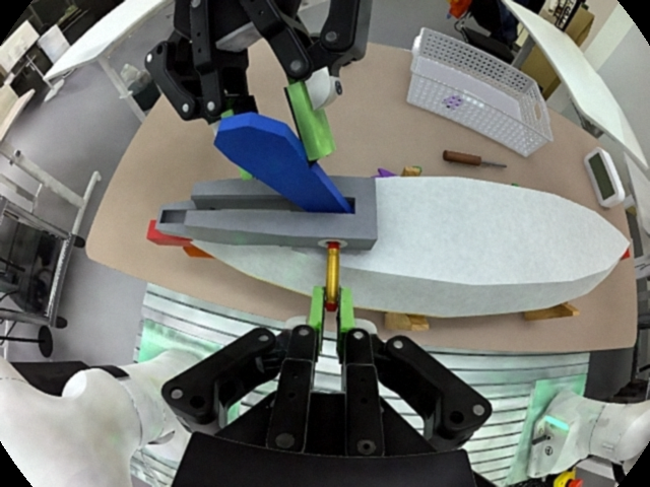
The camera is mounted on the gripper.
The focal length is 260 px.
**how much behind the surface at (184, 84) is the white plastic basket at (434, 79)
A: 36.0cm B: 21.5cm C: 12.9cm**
B

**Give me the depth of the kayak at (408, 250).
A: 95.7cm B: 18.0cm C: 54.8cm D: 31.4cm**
B

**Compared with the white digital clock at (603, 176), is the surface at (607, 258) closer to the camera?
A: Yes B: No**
A

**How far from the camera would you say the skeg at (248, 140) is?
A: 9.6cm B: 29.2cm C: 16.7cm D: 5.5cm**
A

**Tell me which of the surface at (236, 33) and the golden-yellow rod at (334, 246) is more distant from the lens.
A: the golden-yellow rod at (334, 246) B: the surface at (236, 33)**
A

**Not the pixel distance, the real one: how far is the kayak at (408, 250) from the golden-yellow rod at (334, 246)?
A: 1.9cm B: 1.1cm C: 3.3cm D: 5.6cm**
D

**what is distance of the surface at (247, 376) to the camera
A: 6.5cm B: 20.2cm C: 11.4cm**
C

